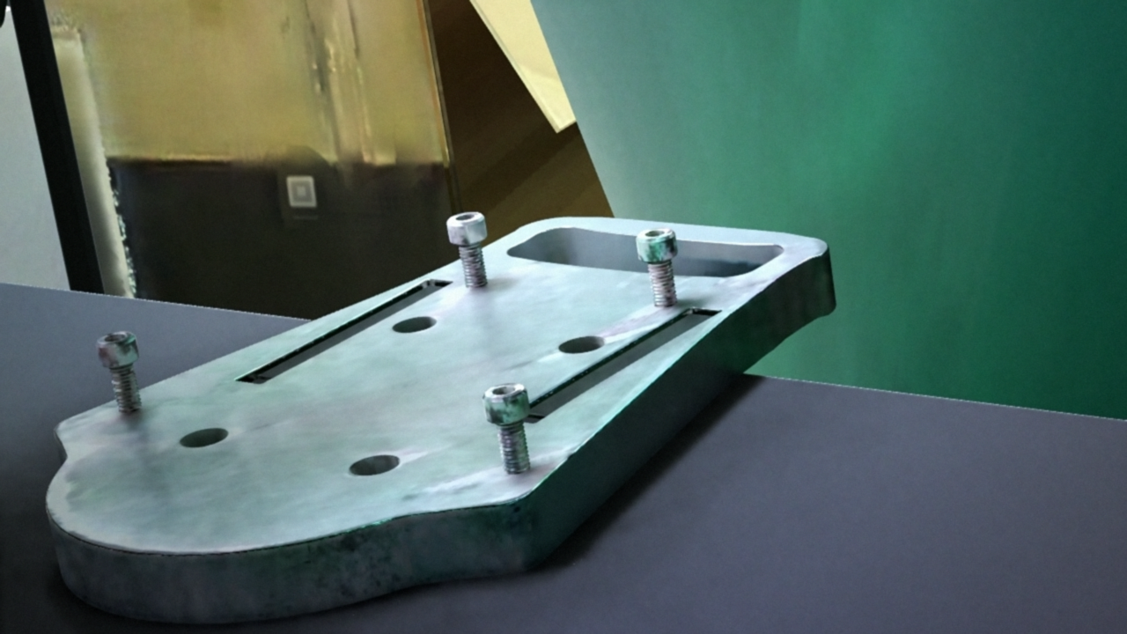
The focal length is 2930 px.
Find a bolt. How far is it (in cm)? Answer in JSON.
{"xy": [113, 355], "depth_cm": 91.8}
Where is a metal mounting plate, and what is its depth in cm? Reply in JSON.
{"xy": [352, 402], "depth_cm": 90.4}
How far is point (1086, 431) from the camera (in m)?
0.849
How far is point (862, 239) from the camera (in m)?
1.043
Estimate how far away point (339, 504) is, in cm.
82.6
